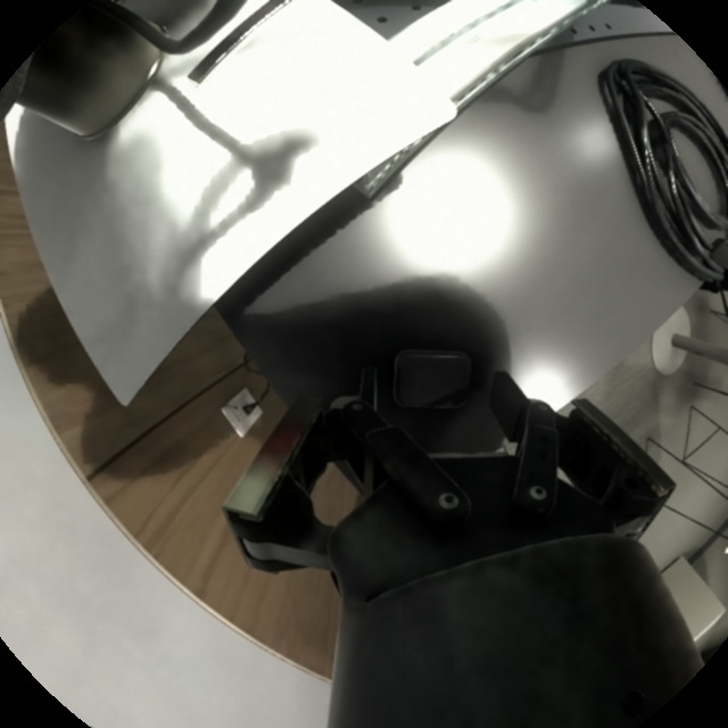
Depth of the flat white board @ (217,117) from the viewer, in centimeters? 8.6 centimeters
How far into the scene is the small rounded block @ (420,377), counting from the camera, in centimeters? 16.6 centimeters
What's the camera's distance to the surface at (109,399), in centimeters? 38.6 centimeters
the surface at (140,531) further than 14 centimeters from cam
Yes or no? yes
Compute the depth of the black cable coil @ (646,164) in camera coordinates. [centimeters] 11.1 centimeters
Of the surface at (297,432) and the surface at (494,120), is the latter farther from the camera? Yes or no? yes
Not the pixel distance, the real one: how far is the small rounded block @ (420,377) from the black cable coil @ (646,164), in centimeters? 20.9 centimeters
